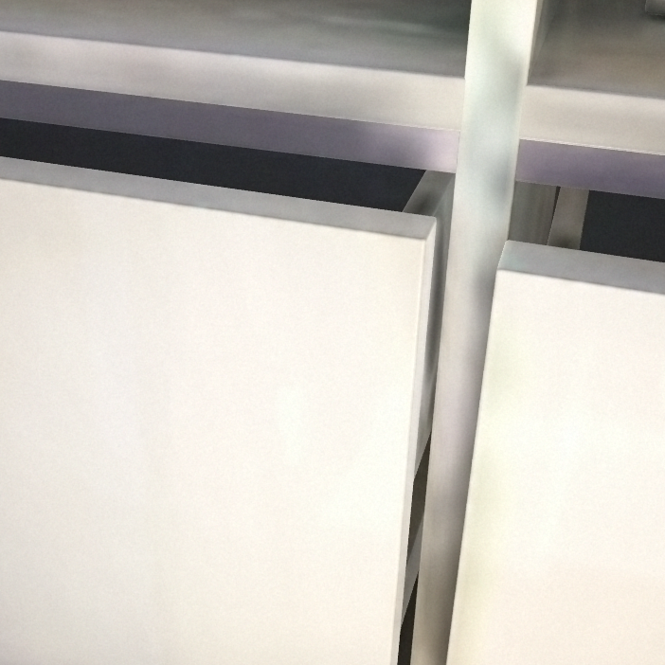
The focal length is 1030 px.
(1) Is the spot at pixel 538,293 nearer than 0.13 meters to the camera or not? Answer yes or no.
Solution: no
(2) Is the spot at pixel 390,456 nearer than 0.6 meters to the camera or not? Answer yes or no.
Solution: yes
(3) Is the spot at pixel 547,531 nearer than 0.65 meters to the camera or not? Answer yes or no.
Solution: yes
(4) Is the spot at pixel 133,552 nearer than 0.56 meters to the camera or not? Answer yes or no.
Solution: yes
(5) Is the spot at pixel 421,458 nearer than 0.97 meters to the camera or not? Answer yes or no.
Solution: yes
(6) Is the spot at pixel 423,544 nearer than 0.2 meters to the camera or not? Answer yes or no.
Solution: no
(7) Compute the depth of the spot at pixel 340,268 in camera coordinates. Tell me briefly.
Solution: Estimated at 0.324 meters.
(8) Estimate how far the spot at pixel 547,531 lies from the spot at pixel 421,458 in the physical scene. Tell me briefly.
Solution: About 0.137 meters.
